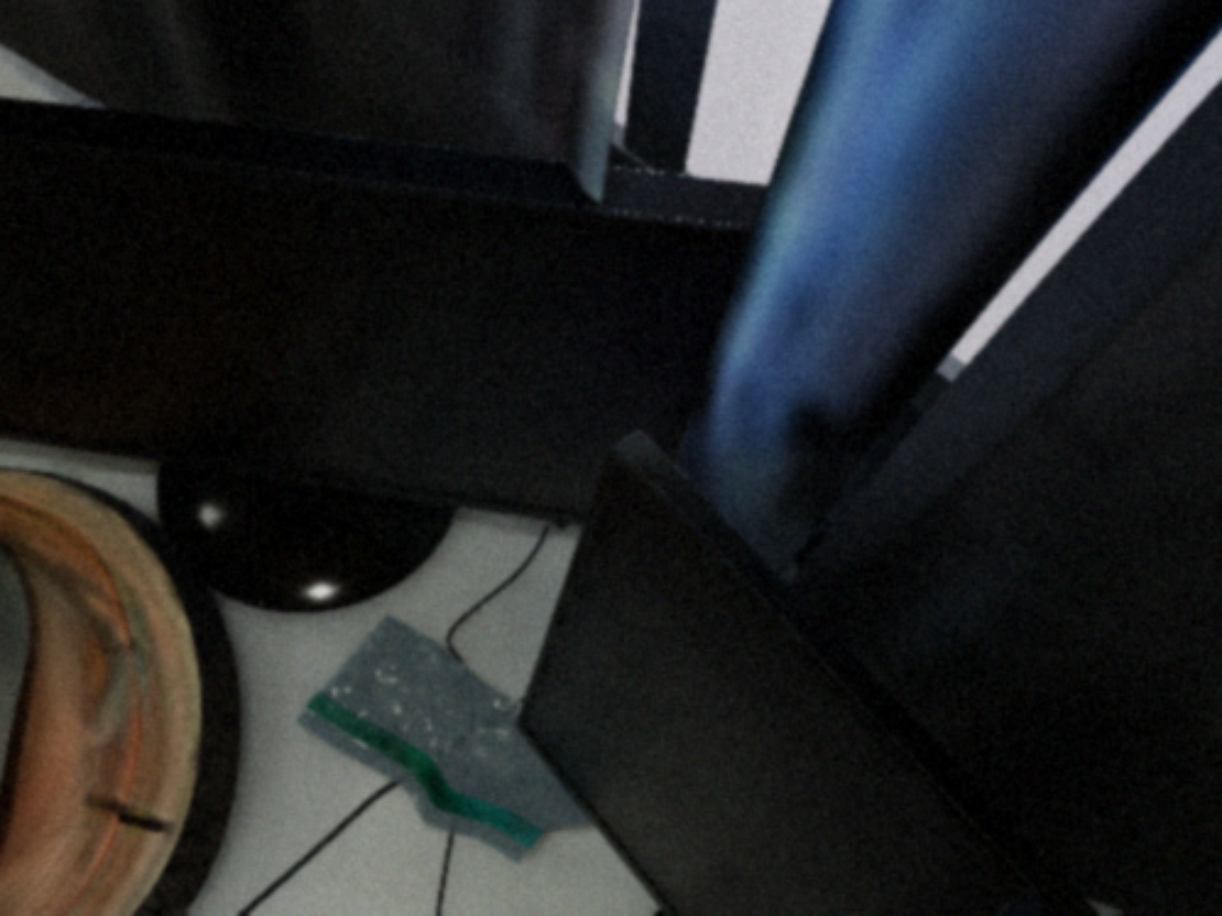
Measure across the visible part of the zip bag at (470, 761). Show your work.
Physical size ≈ 17.4 cm
Opposite edges: (345, 663), (558, 830)
Size in the image = √((558 - 345)² + (830 - 663)²) = 271 px
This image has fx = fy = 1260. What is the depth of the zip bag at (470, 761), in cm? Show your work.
Depth = focal length · physical size / size in the image = 1260 · 17.4 / 271 = 80.9 cm
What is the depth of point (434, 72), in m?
0.505
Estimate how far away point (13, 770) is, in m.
0.758
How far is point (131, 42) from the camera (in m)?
0.758
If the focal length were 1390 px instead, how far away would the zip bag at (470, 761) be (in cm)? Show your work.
Depth = focal length · physical size / size in the image = 1390 · 17.4 / 271 = 89.2 cm
